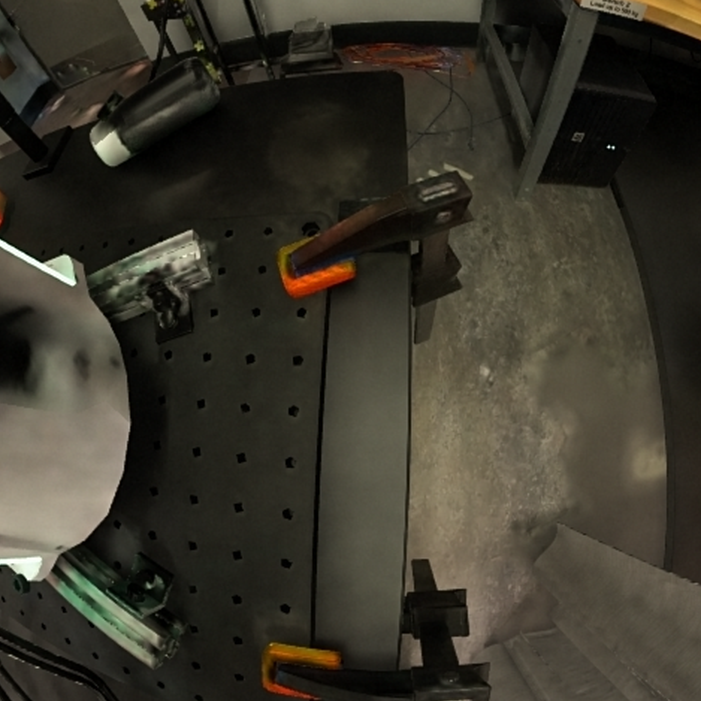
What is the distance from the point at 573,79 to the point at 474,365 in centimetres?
79.3

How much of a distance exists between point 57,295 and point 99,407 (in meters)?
0.058

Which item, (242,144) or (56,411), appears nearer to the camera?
(56,411)

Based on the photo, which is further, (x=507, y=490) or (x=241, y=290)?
(x=507, y=490)

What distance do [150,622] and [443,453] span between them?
3.026 ft

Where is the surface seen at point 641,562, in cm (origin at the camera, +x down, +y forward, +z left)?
(35.8, 44.6, -46.2)

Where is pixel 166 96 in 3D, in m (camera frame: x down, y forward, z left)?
(-0.192, 0.233, 0.145)

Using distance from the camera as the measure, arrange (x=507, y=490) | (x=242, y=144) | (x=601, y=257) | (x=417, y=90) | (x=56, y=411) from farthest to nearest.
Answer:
(x=417, y=90) → (x=601, y=257) → (x=507, y=490) → (x=242, y=144) → (x=56, y=411)

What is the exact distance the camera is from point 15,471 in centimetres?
10.1

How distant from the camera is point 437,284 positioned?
0.860 feet

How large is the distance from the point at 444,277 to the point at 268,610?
0.745ft

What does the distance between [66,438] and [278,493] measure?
100 mm

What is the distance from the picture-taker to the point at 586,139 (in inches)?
35.77

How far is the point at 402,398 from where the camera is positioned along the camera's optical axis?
0.196m

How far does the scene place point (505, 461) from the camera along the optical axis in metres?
0.965

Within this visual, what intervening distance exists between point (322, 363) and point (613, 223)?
1.368 metres

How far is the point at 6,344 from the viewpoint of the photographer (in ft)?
0.338

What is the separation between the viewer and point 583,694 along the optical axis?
17.87 inches

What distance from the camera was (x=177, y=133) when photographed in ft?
0.888

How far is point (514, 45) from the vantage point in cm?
105.9

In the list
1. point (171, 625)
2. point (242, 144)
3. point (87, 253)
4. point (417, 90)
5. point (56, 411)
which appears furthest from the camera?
point (417, 90)

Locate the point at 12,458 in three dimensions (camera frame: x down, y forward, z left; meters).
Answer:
(0.042, 0.100, 0.120)
